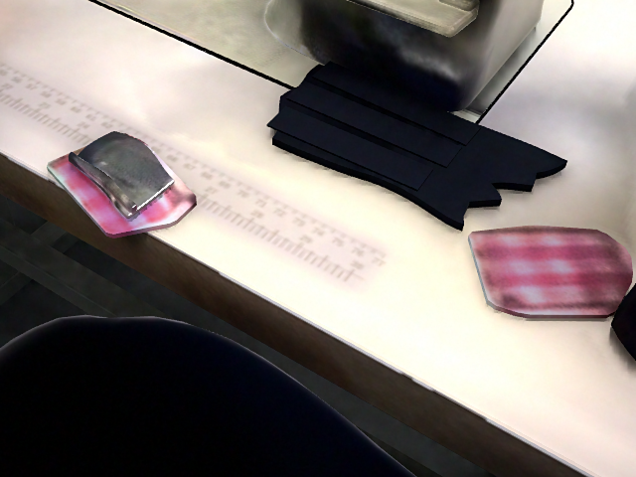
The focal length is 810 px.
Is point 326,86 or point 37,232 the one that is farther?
point 37,232

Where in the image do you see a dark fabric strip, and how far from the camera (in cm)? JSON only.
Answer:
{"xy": [439, 149], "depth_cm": 38.1}

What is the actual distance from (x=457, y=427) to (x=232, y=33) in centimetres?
25.2

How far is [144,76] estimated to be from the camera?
1.373 ft

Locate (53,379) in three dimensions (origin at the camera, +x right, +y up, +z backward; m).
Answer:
(-0.102, -0.054, -0.315)

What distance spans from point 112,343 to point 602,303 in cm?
19.6

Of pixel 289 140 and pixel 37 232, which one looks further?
pixel 37 232

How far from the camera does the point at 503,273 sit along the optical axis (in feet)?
1.10

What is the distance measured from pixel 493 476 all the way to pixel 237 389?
0.90 m

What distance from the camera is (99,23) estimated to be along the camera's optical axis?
0.45 m

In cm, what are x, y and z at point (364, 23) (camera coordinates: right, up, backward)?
(2.3, 10.7, -40.6)

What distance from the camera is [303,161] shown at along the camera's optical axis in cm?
38.1

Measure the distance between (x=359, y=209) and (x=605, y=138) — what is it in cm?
13.7

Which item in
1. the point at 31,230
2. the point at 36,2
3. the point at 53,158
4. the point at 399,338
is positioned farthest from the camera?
the point at 31,230

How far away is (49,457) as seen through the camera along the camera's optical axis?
0.988 ft

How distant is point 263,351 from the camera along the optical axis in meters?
1.22

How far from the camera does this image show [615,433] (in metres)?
0.29

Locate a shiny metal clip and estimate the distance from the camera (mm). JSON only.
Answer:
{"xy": [128, 165], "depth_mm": 363}

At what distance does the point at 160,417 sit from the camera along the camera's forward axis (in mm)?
290
